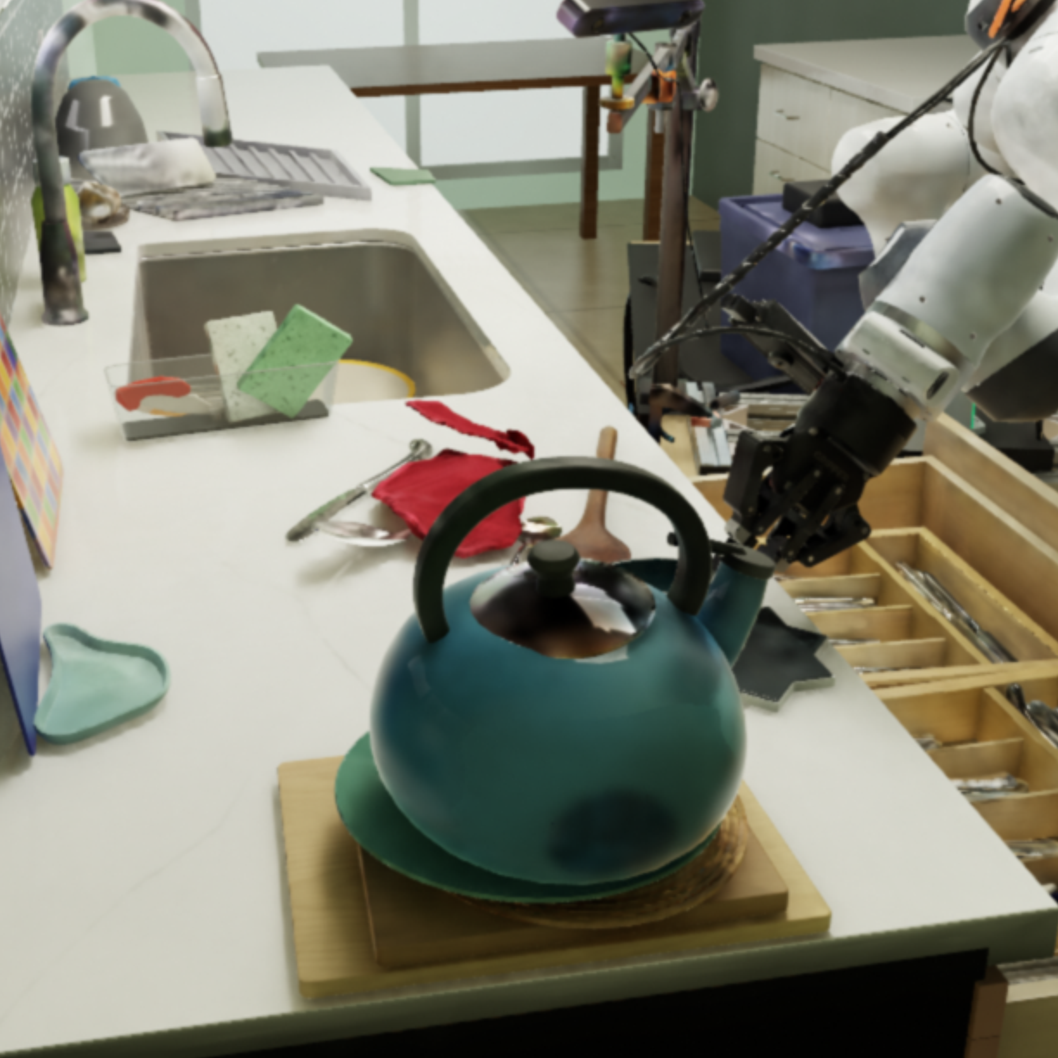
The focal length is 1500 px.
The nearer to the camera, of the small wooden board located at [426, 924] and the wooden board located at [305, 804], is the small wooden board.
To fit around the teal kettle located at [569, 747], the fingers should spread 19 cm.
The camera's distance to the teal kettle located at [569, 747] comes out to 74 cm.
